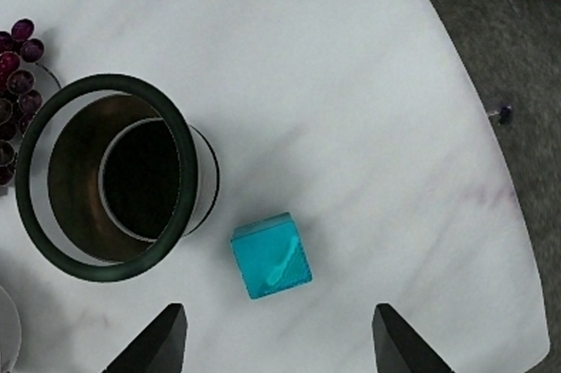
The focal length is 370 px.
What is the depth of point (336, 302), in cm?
25.3
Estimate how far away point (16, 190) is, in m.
0.135
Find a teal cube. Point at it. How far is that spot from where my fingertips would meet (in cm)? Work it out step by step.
Where the fingertips would meet: pixel (279, 316), depth ~ 11.5 cm
Teal cube: pixel (274, 255), depth ~ 20.6 cm
Ahead = object depth - fingertip depth = 20.6 - 11.5 = 9.1 cm
Right of the fingertips ~ -0.4 cm
Down from the fingertips ~ -1.4 cm
Total distance = sqrt(ahead**2 + right**2 + down**2) = sqrt(9.1**2 + (-0.4)**2 + (-1.4)**2) = 9.2 cm
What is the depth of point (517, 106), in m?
0.954
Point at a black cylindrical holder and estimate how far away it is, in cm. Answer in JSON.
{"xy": [117, 157], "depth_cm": 22.9}
